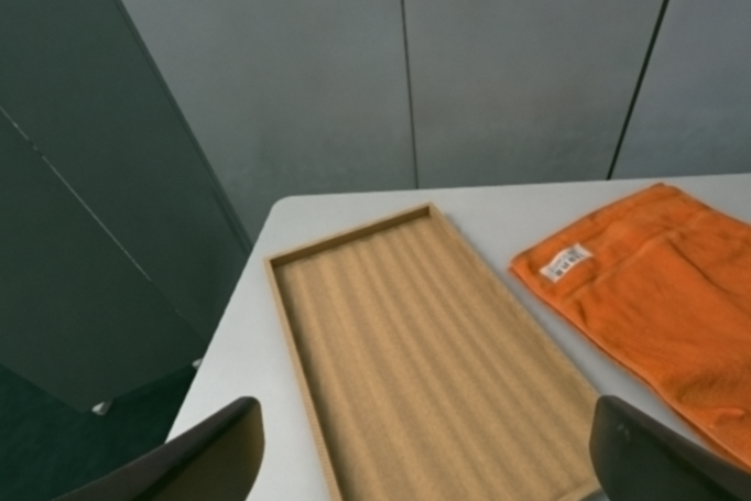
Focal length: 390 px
**Give me the depth of the surface at (x=395, y=370). [centimeters] A rough figure will do.**
Estimated at 43 cm.

**Determine the left-right offset of the surface at (x=395, y=370) from the fingertips. [centimeters] A rough figure will do.**
Something like 3 cm to the left.

